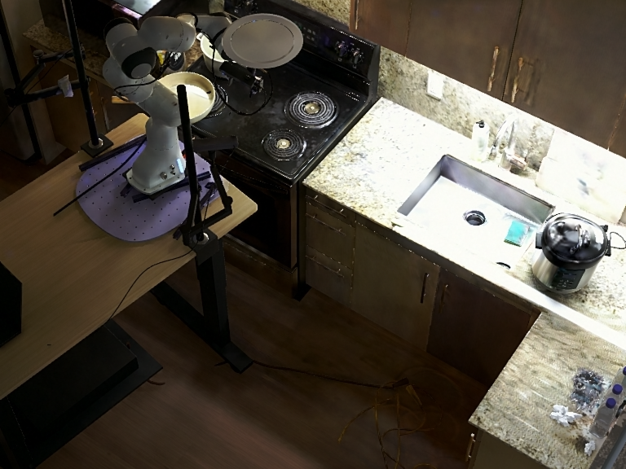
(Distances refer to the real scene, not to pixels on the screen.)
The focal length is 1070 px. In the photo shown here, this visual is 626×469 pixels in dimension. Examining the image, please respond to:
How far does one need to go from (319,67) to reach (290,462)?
5.576ft

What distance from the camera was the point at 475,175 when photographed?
14.621 ft

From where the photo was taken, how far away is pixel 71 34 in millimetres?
3621

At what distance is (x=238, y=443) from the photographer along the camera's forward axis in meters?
4.570

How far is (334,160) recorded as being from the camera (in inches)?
175.05

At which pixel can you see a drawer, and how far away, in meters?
(331, 231), 4.541 meters

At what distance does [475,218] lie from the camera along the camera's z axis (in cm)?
450.0

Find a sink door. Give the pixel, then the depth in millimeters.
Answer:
(394, 270), 4453 millimeters

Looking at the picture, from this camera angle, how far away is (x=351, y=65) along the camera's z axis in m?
4.477

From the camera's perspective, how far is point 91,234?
3.803 metres

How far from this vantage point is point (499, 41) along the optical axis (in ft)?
11.990

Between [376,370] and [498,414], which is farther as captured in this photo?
[376,370]

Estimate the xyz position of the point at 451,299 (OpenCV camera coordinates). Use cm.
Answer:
(56.2, 26.4, 434.8)

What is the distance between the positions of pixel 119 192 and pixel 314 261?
3.666 ft

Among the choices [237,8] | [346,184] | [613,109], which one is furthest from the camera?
[237,8]

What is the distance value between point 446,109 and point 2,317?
79.43 inches

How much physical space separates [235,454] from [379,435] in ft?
2.036

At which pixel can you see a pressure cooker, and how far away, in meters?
(564, 240), 3.889 meters

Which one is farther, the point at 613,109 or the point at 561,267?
the point at 561,267

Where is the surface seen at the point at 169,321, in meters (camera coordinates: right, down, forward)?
(-0.667, 0.402, 4.955)
